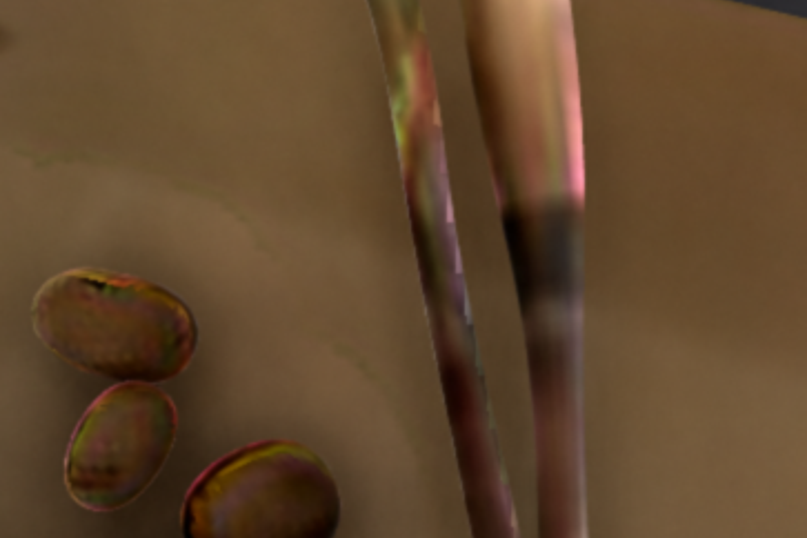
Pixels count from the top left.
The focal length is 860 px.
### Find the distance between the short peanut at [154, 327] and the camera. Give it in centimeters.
That's 10.1 cm.

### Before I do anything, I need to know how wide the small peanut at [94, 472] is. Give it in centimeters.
My estimate is 1.1 cm.

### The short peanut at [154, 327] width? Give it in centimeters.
It measures about 1.3 cm.

